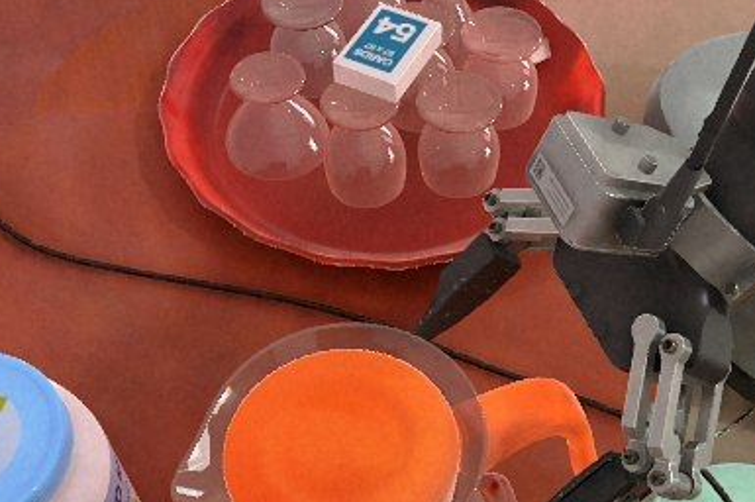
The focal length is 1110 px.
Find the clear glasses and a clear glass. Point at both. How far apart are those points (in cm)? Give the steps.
Clear glasses: at (271, 79), depth ≈ 87.4 cm
Clear glass: at (365, 134), depth ≈ 85.2 cm
Difference across the image ≈ 9.1 cm
Depth difference = 87.4 − 85.2 = 2.2 cm
Total distance = √(difference across the image² + depth difference²) = √(9.1² + 2.2²) = 9.4 cm
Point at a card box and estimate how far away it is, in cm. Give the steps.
Pixel: (375, 67)
Edges: (359, 31), (417, 74)
Size in the image = √((417 − 359)² + (74 − 31)²) = 72 px
True size ≈ 5.6 cm
Depth = focal length × true size ÷ size in the image = 1110 × 5.6 ÷ 72 = 86.3 cm
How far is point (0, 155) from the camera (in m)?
0.919
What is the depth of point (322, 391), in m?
0.424
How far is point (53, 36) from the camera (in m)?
1.001
